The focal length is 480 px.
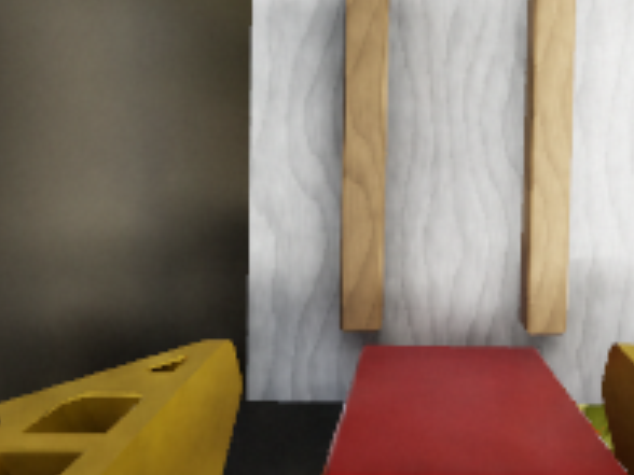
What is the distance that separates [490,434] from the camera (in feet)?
0.246

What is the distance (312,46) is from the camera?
11.5cm

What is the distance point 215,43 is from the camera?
183 mm

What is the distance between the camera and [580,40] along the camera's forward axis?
0.328ft

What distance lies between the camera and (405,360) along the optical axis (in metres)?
0.108

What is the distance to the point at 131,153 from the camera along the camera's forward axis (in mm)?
195

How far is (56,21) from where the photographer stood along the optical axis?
19.5cm

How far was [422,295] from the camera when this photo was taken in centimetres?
11.7
